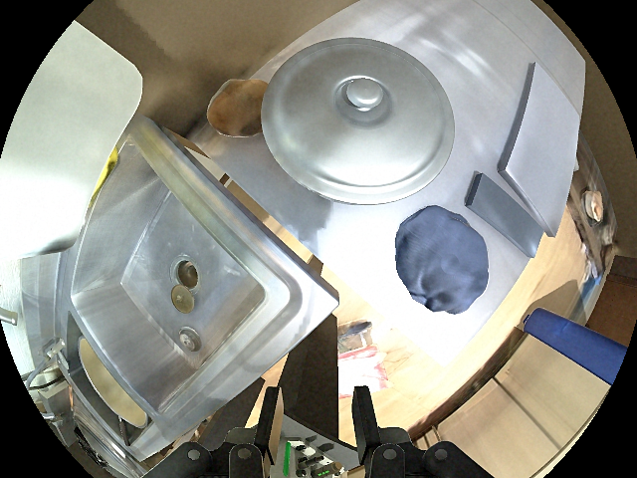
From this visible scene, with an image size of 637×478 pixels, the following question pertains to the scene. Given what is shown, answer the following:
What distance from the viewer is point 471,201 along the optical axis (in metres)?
0.240

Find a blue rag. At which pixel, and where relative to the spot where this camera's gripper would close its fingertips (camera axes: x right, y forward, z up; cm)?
(442,282), offset (15.7, 15.5, 2.8)

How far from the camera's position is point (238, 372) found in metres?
0.295

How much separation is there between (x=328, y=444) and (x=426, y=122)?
506 mm

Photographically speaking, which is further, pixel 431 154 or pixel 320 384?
pixel 320 384

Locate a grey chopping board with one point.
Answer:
(524, 168)

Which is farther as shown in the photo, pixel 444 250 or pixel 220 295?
pixel 220 295

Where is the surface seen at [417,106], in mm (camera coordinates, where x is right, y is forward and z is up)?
(85, 158, 114)

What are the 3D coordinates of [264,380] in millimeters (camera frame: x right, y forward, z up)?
(-321, 1132, -840)

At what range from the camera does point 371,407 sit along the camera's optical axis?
0.257 ft

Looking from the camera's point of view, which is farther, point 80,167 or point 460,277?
point 460,277

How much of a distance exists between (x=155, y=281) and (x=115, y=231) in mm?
198

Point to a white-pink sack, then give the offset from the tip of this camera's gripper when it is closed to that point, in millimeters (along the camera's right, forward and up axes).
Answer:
(351, 362), offset (138, 732, -428)

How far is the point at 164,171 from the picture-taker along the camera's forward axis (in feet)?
0.953

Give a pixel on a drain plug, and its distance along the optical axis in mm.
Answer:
(192, 343), 536 mm

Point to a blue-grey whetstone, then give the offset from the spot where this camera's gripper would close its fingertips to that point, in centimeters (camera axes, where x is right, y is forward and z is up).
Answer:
[502, 213], offset (24.8, 13.5, 11.7)

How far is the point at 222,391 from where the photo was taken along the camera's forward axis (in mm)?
301

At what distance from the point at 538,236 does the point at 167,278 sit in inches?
33.23

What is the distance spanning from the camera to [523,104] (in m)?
0.225

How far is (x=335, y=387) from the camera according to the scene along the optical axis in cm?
54.8

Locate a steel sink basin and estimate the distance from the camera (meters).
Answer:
[161,237], 0.530 meters

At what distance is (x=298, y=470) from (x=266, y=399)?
0.365 meters

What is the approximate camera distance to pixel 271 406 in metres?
0.080
